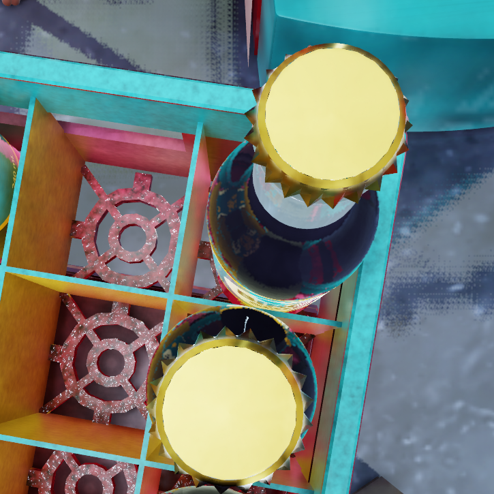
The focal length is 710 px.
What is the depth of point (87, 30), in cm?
83.6
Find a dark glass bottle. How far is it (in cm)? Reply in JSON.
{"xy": [273, 221], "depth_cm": 17.4}
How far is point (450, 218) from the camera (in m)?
0.808
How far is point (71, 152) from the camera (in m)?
0.325
